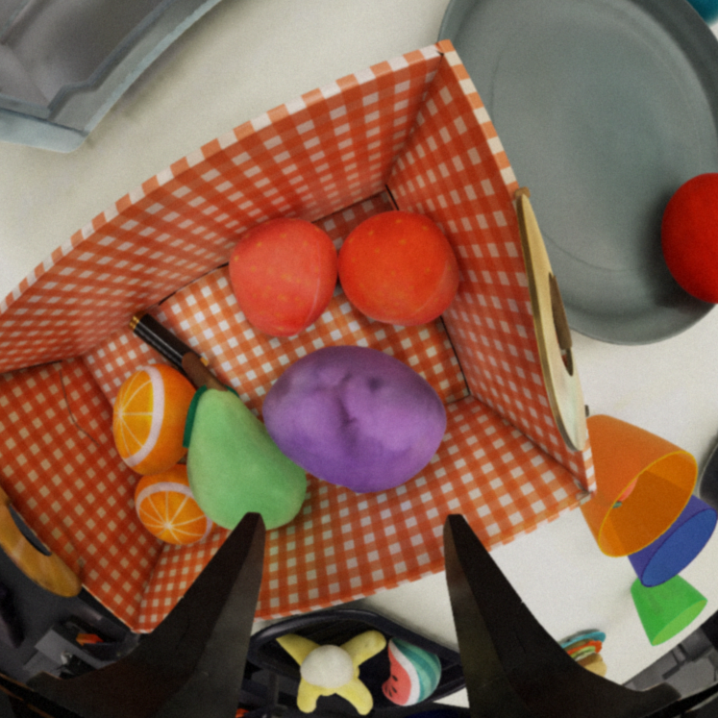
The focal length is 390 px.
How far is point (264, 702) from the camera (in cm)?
31.1
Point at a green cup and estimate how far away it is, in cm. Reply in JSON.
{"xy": [677, 605], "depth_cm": 23.2}
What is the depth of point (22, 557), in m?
0.105
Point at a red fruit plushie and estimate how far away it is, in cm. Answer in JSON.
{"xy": [284, 303], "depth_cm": 15.8}
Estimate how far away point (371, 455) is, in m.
0.146
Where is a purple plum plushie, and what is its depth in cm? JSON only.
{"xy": [361, 435], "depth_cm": 14.6}
